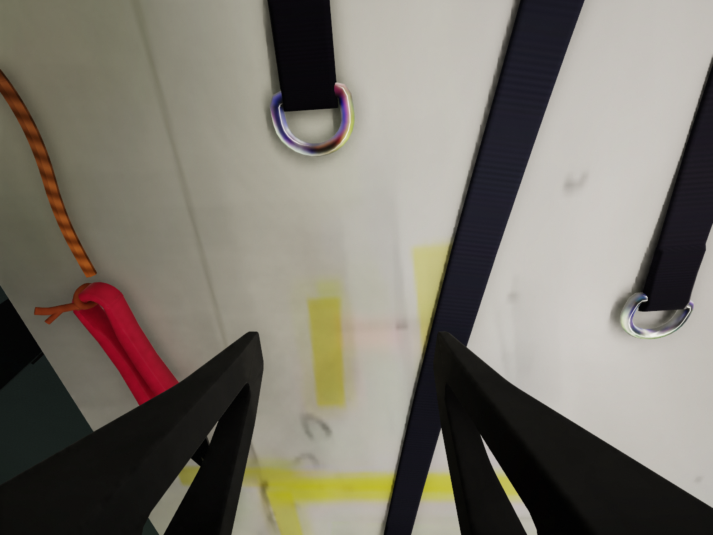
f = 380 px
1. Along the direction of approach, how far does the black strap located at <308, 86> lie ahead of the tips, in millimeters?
The black strap located at <308, 86>: 34 mm.
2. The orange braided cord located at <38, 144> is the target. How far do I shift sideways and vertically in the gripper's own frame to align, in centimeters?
It's 10 cm to the left and 5 cm up in the gripper's frame.
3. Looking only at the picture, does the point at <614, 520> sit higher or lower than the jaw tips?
In the picture, the point at <614, 520> appears lower than the jaw tips.
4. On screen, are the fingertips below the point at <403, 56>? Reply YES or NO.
YES.
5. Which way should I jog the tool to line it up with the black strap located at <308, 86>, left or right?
I'm going with left.
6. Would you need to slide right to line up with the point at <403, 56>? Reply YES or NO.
YES
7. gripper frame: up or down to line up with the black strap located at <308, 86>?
Move up.
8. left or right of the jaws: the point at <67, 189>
Looks like left.
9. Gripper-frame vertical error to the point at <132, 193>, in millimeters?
The TCP, moving up or down in the tool frame to center on the point at <132, 193>, needs to go 34 mm up.
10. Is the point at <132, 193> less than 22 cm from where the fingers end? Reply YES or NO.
YES
